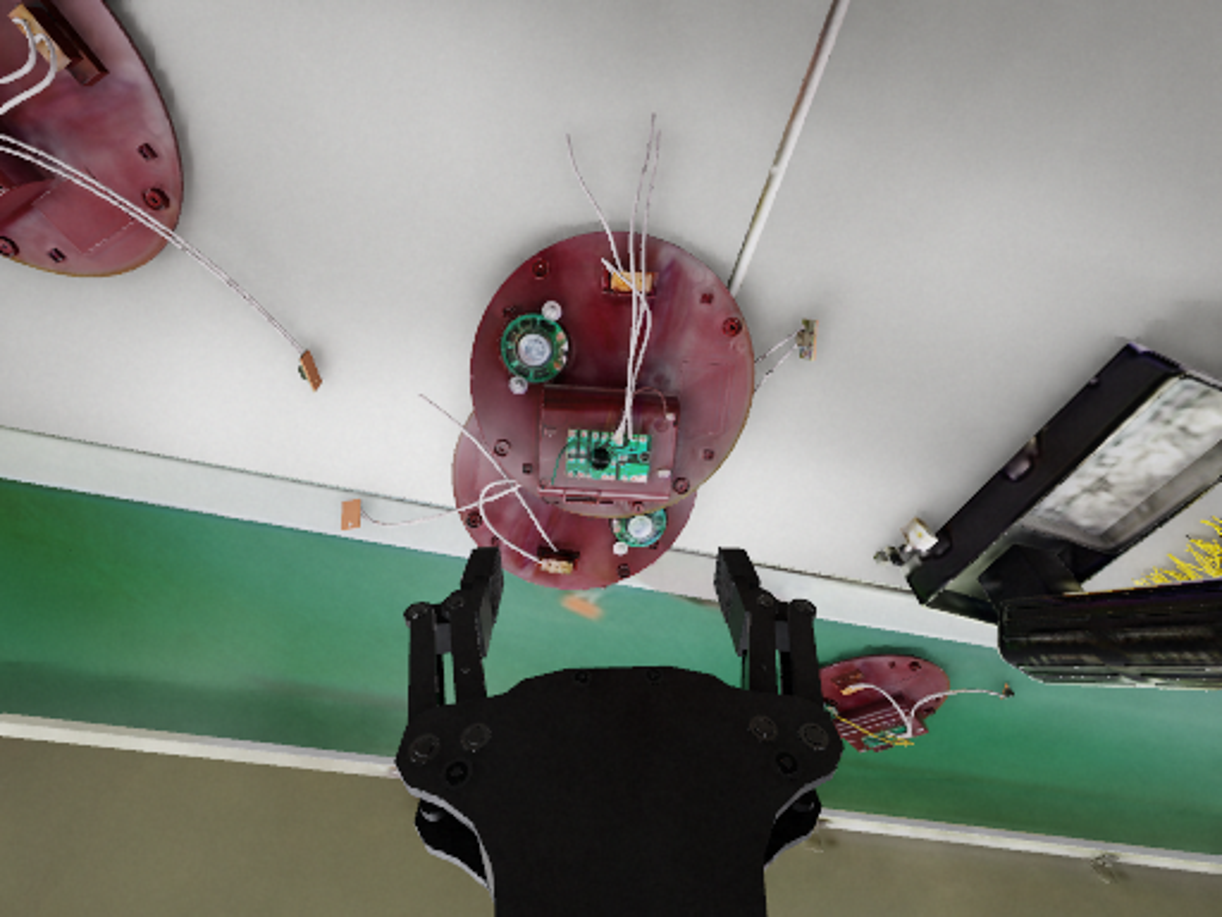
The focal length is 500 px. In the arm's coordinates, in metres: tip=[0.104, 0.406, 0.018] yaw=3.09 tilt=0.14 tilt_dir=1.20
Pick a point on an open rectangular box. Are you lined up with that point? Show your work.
Open rectangular box: at (1053, 533)
Spot straight below the gripper: (611, 465)
Offset right in the image: about 0.235 m
Offset up in the image: about -0.052 m
Image right, in the arm's axes = (cos(yaw), sin(yaw)) = (cos(3.09), sin(3.09)) = (-0.999, 0.052)
Image up, in the arm's axes = (-sin(yaw), cos(yaw)) = (-0.052, -0.999)
Move = offset right * image right + offset up * image up = 0.235 * (-0.999, 0.052) + (-0.052) * (-0.052, -0.999) = (-0.232, 0.064) m
Target = tip + move = (0.104, 0.406) + (-0.232, 0.064) = (-0.128, 0.470) m
Distance to move = sqrt((-0.232)^2 + 0.064^2) = 0.241 m
Lined up (within 0.02 m)? 0.241 >= 0.02, so no
